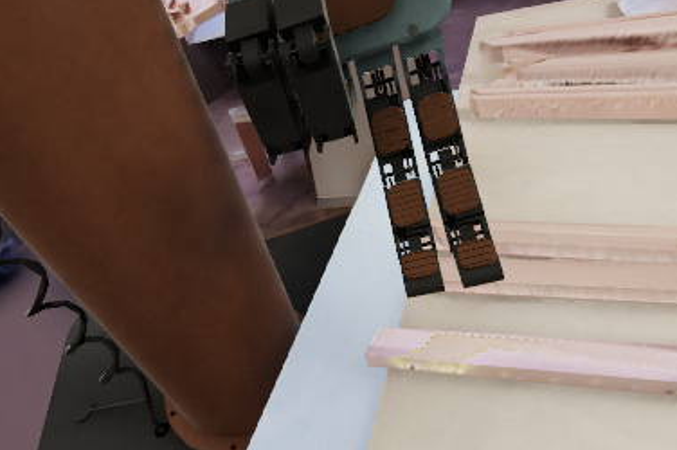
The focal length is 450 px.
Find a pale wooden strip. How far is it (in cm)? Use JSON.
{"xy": [616, 371], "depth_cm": 22.6}
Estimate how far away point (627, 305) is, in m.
0.263
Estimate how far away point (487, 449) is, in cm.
23.1
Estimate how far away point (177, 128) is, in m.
0.262
